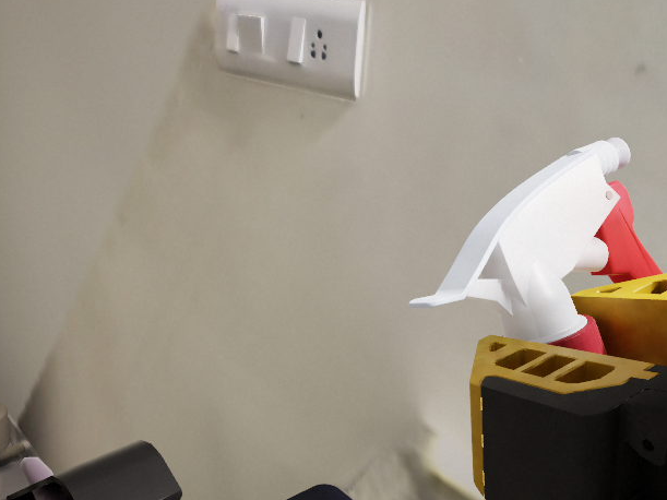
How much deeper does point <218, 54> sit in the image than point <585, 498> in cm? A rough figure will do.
Looks like 71 cm.
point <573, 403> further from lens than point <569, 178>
No
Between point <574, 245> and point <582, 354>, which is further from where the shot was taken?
Farther: point <574, 245>
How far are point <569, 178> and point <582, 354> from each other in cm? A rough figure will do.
I'd say 6 cm.
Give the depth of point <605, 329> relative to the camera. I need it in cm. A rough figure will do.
About 21 cm.
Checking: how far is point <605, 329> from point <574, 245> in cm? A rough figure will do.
approx 3 cm
